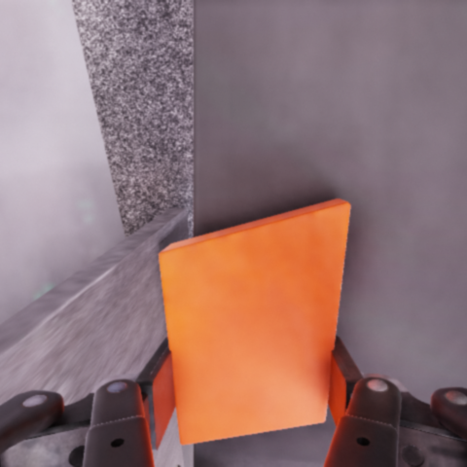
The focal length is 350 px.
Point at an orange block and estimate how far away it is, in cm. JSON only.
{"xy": [287, 270], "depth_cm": 11.6}
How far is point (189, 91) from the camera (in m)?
0.876
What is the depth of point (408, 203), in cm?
12.9
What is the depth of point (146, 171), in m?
0.930
